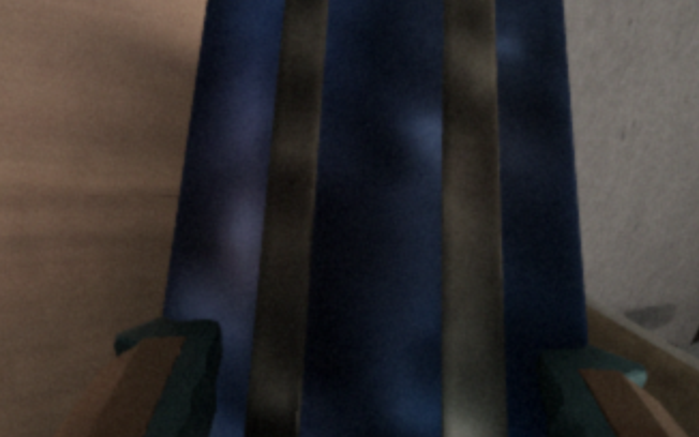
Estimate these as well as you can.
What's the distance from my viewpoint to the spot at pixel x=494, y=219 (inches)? Close to 3.8 in.
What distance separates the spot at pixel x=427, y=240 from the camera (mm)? Looks like 95 mm.
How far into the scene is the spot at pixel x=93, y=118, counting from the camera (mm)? Estimated at 317 mm.
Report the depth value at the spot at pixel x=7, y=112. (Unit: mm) 289 mm, roughly.
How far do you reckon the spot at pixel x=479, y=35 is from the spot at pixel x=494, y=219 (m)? Just about 0.030 m.
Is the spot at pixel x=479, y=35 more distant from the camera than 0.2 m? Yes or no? no
